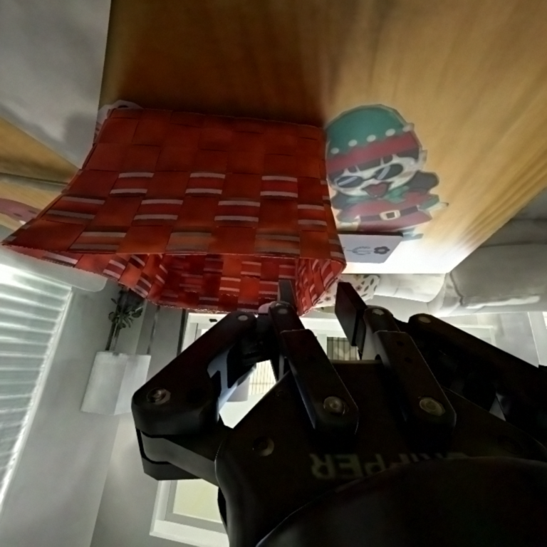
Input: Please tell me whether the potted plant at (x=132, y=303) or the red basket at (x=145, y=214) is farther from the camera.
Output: potted plant
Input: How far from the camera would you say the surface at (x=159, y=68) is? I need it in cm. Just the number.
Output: 12.8
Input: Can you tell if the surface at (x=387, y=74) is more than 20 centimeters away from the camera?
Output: No.
